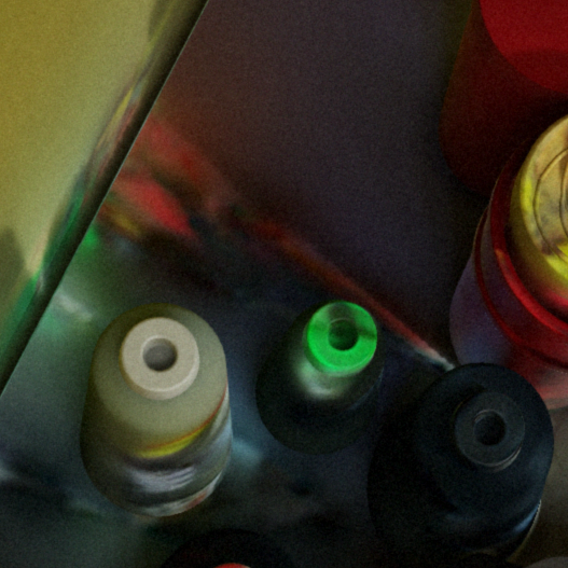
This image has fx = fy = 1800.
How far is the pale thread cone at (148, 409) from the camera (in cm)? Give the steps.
Physical span ≈ 4.3 cm
Edges: (84, 409), (230, 409)
Apparent span = 230 - 84 = 146 px
Depth = focal length · physical span / apparent span = 1800 · 4.3 / 146 = 53.0 cm
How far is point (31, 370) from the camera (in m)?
0.62
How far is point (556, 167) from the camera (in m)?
0.51
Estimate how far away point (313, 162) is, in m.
0.65
